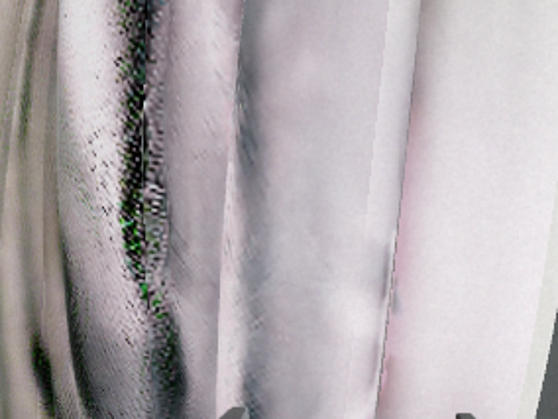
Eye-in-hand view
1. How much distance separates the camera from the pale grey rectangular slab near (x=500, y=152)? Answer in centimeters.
10.8 centimetres
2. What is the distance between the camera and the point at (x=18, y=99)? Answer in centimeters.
17.9 centimetres
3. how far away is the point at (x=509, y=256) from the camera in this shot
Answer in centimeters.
10.9 centimetres
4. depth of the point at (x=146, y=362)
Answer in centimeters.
15.7 centimetres
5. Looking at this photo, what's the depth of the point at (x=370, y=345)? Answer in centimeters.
12.5 centimetres
